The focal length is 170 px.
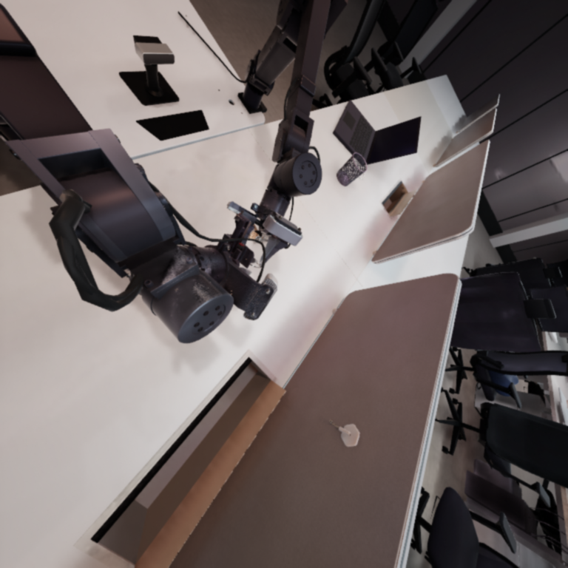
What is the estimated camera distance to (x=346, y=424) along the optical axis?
29.5 centimetres

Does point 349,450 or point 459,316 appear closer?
point 349,450

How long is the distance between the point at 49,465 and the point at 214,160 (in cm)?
73.8

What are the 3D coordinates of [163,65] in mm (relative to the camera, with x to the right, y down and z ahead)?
(-353, -638, 506)

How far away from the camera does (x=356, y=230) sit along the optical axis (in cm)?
80.5

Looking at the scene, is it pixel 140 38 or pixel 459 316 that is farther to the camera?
pixel 459 316

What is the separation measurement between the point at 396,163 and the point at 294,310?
1.287 m

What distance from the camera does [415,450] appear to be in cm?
21.8

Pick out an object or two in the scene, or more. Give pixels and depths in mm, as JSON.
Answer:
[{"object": "mesh pen pot", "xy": [342, 178], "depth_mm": 791}, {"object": "open laptop", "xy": [362, 137], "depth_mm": 966}, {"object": "cable hatch lid", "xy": [160, 554], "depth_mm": 294}]

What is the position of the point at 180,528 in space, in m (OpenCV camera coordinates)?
(-0.183, 0.434, 0.308)

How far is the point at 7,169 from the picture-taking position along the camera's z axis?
0.834 metres

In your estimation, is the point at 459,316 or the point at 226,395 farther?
the point at 459,316

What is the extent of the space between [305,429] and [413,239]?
0.730 meters

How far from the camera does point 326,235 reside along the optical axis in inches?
27.62

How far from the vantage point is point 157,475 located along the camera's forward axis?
1.376ft

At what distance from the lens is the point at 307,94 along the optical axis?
1.036ft

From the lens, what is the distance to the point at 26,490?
0.270 metres

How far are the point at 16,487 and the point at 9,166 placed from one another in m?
1.396
